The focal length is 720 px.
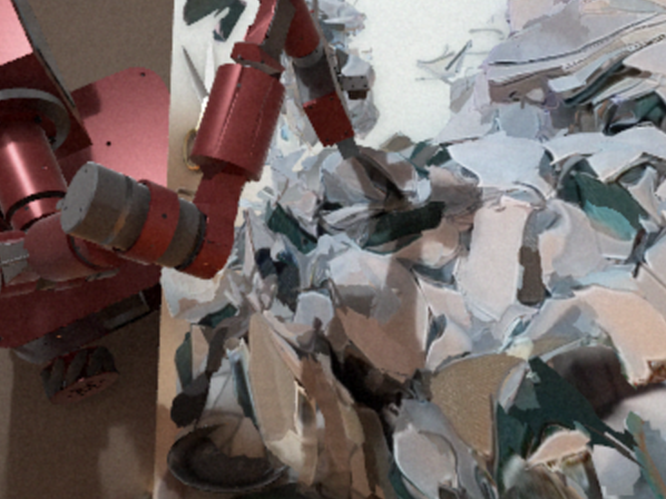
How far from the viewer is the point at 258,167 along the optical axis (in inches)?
27.26

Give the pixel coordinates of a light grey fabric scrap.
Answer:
(510, 158)

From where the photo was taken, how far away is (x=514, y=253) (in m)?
0.865

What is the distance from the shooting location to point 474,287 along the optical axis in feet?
2.855

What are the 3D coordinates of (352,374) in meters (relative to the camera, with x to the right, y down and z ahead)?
(0.024, 0.153, 0.873)

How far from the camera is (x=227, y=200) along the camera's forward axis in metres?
0.686

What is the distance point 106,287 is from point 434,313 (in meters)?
0.943

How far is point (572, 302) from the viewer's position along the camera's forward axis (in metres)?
0.820

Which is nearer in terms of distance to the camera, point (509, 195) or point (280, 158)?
point (509, 195)

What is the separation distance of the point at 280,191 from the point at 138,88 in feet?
2.668

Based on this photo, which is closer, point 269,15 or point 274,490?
point 269,15

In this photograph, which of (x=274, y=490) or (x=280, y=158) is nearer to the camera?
(x=274, y=490)

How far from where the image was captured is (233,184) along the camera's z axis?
691 millimetres

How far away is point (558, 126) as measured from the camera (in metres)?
1.037

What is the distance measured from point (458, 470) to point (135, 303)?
1.079 m

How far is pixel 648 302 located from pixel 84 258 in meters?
0.613

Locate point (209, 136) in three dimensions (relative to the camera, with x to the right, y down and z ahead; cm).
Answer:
(-11.6, -10.5, 67.7)

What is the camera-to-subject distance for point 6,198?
97.2 centimetres
